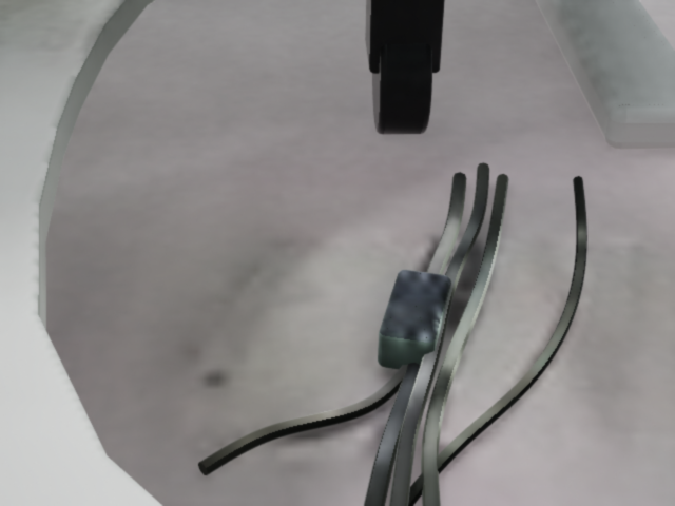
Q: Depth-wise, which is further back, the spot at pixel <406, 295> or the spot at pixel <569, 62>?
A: The spot at pixel <569, 62>, it's more distant.
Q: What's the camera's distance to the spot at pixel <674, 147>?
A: Estimated at 68.2 cm.
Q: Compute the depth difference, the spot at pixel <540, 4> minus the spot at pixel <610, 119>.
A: The spot at pixel <540, 4> is farther by 18.7 cm.
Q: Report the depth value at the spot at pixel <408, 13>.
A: It's about 63.7 cm away.
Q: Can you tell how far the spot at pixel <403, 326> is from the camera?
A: The camera is 49.9 cm from the spot at pixel <403, 326>.
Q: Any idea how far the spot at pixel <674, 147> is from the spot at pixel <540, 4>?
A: ~23.0 cm
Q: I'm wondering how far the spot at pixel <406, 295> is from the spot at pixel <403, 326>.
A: Somewhere around 2.4 cm.
